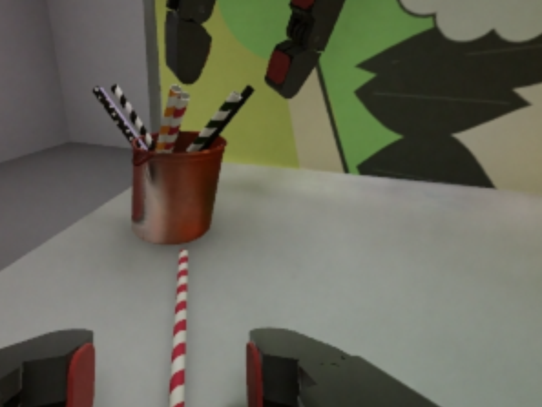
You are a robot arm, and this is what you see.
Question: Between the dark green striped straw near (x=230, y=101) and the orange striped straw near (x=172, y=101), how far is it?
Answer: 53mm.

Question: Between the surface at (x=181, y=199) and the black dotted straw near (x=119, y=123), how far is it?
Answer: 113mm.

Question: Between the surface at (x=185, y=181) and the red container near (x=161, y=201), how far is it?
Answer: 33mm.

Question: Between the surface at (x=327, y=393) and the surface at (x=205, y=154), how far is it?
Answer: 245mm.

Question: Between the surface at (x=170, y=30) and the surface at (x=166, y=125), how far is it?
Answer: 95mm.

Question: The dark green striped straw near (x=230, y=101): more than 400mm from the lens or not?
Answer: No.

